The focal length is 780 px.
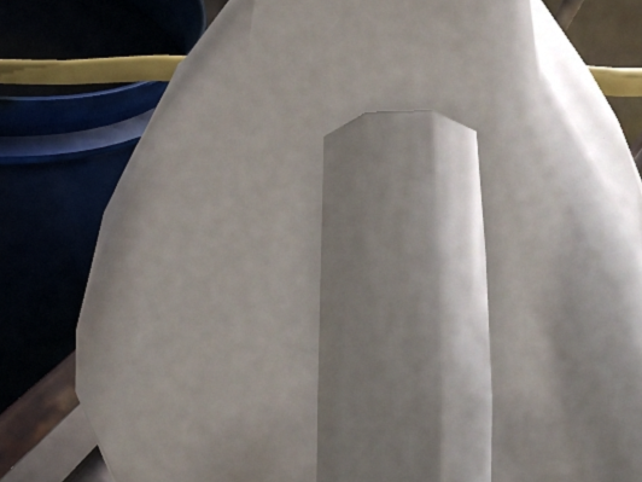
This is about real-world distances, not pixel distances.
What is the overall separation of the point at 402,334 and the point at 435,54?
0.123ft

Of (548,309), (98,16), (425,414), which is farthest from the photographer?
(98,16)

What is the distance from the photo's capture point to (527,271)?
0.104 metres

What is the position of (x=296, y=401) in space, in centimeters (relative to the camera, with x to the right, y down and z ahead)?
(-0.3, 2.3, 11.2)

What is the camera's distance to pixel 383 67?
0.099 metres

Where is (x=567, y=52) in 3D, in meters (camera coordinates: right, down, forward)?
(0.039, -0.030, 0.123)

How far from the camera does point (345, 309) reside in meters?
0.086

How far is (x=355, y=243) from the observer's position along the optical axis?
88 mm

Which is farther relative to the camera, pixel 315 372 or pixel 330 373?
pixel 315 372

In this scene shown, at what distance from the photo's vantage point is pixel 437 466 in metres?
0.080

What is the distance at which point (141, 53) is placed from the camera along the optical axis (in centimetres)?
96.3

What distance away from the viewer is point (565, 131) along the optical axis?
0.355ft

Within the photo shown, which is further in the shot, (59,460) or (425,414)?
(59,460)

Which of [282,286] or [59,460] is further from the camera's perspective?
[59,460]

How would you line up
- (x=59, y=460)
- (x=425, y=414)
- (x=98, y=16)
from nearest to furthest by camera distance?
1. (x=425, y=414)
2. (x=59, y=460)
3. (x=98, y=16)

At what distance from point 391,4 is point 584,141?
0.118 ft

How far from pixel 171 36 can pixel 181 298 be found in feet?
3.109

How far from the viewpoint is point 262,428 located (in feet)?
0.379

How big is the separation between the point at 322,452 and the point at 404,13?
54mm

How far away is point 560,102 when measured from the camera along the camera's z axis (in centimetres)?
11.0

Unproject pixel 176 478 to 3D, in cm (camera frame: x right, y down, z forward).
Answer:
(-2.3, 3.7, 12.5)

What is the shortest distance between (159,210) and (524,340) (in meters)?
0.057
